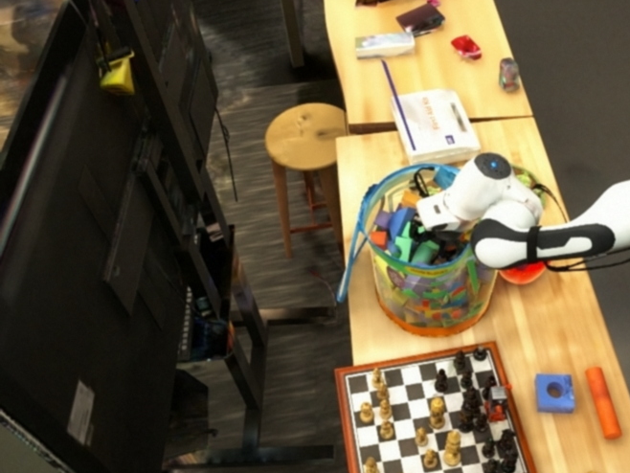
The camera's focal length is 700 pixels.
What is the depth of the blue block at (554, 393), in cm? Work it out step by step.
Actual size ≈ 8.0 cm
Edges: (554, 374), (554, 412)
Size in the image = 412 - 374 = 38 px
Depth = focal length × actual size / size in the image = 700 × 8.0 / 38 = 147.4 cm
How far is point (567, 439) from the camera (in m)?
1.473
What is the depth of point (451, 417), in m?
1.498
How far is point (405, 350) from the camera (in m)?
1.626
